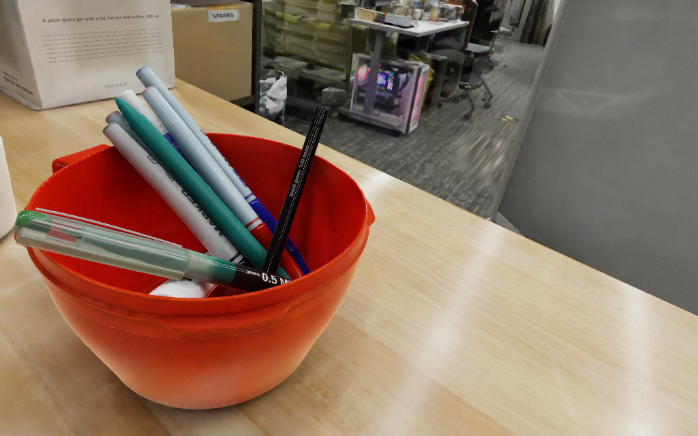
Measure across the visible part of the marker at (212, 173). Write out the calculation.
Physical size ≈ 8.8 cm
Edges: (145, 88), (254, 227)
Size in the image = √((254 − 145)² + (227 − 88)²) = 177 px
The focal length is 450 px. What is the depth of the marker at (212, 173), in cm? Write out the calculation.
Distance from the camera = focal length × physical size ÷ size in the image = 450 × 8.8 ÷ 177 = 22.4 cm
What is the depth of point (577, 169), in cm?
148.8
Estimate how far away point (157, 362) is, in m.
0.155
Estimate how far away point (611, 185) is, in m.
1.368
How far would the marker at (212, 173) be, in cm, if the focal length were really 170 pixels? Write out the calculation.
Distance from the camera = focal length × physical size ÷ size in the image = 170 × 8.8 ÷ 177 = 8.5 cm
